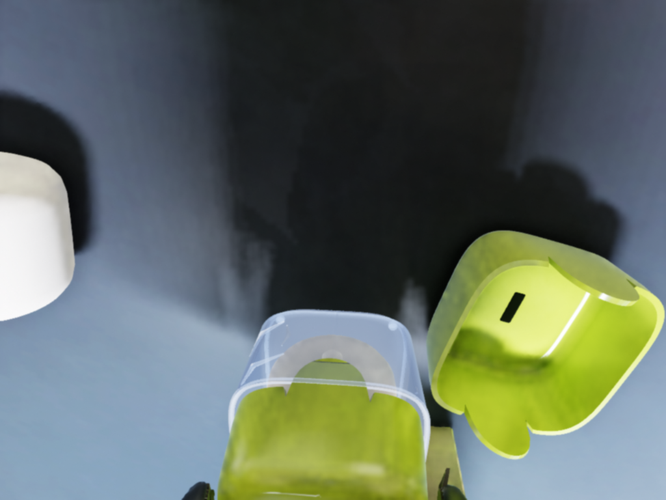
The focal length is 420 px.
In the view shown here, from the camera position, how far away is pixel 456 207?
105 mm

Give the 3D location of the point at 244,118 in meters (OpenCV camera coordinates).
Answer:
(-0.020, -0.031, 0.098)

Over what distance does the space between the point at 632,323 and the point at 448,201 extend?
0.165 feet

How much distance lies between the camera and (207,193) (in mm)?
107

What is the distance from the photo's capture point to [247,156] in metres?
0.102

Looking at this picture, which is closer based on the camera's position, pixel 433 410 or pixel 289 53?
pixel 289 53

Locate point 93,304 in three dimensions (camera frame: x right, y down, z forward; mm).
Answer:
(-71, 16, 125)

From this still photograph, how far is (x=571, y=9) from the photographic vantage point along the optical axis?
8.5cm

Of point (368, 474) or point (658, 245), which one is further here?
point (658, 245)

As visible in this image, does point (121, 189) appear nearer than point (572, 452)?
Yes

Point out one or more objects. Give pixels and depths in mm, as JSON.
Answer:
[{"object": "clear container", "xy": [374, 341], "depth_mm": 104}, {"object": "green container", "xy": [558, 348], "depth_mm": 117}]

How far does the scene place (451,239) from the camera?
10.9 centimetres

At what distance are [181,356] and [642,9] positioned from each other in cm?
14.4

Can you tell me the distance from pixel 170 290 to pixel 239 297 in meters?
0.020

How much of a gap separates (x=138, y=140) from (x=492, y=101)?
8.3cm

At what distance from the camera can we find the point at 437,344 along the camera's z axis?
0.334 feet

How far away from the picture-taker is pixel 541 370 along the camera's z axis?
120 mm

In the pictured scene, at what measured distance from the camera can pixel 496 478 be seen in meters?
0.148
